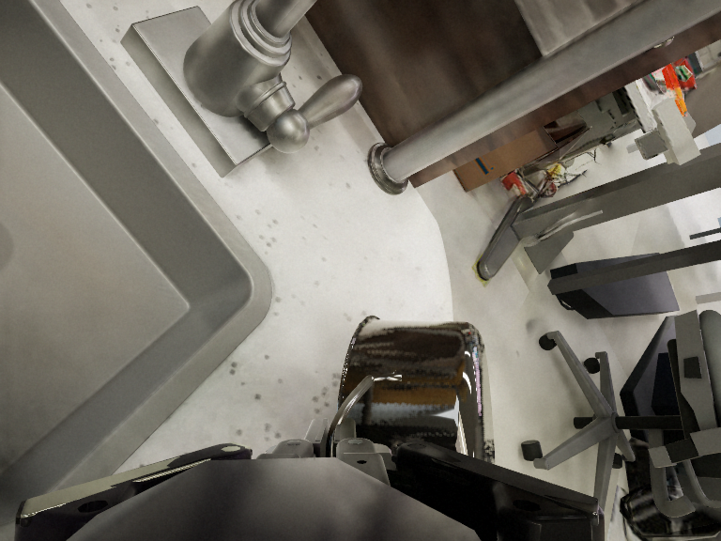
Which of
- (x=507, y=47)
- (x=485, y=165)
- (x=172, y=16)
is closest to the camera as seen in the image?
(x=172, y=16)

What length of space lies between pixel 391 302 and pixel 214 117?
0.179 m

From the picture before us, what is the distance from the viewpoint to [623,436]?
1619 millimetres

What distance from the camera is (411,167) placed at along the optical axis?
0.362m

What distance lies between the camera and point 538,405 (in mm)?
1555

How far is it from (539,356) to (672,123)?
88.0 centimetres

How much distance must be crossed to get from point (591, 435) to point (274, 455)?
162.1cm

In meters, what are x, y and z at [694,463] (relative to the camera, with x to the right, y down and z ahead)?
(0.870, 0.503, 1.199)

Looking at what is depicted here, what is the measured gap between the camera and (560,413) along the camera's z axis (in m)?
1.644

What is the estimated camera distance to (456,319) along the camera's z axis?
4.465 feet

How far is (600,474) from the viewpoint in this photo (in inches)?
59.00

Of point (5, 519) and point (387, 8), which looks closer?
point (5, 519)

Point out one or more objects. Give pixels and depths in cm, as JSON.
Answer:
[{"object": "tap lever", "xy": [281, 126], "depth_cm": 25.7}, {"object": "desk chair", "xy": [704, 333], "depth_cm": 124.1}]

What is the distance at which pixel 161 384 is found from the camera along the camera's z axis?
0.742 ft

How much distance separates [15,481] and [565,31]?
1.203 ft

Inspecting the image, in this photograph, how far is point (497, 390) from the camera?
141.3 cm

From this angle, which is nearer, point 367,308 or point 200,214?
point 200,214

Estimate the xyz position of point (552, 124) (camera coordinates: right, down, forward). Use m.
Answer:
(0.676, -0.514, 1.620)
